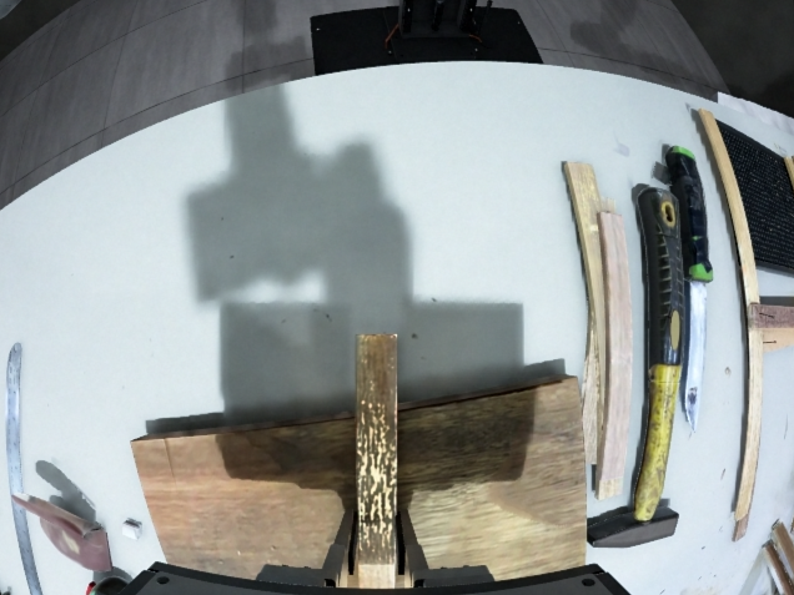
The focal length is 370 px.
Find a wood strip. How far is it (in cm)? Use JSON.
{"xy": [380, 447], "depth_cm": 18.1}
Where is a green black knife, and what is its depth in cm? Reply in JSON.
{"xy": [693, 227], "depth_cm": 20.0}
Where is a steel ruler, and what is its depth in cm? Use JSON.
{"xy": [15, 384], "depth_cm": 21.9}
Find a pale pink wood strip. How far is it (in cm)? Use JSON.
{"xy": [613, 402], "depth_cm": 20.2}
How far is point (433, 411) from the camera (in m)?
0.197
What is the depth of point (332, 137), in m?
0.220
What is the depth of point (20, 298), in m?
0.221
